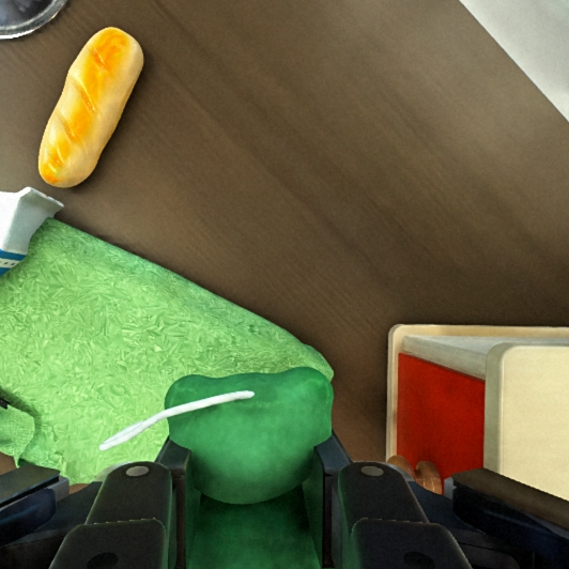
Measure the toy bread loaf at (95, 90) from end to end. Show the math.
Actual span ~ 9.7 cm
Edges: (53, 185), (122, 31)
Span in pixels = sqrt((122 - 53)**2 + (185 - 31)**2) = 169 px
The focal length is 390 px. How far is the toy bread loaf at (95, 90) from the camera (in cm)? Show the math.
Depth = focal length * actual span / span in pixels = 390 * 9.7 / 169 = 22.4 cm
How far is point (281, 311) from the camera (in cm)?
24.4
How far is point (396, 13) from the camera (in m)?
0.244
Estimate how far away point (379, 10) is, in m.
0.243
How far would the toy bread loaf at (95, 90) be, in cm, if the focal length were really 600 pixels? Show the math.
Depth = focal length * actual span / span in pixels = 600 * 9.7 / 169 = 34.4 cm
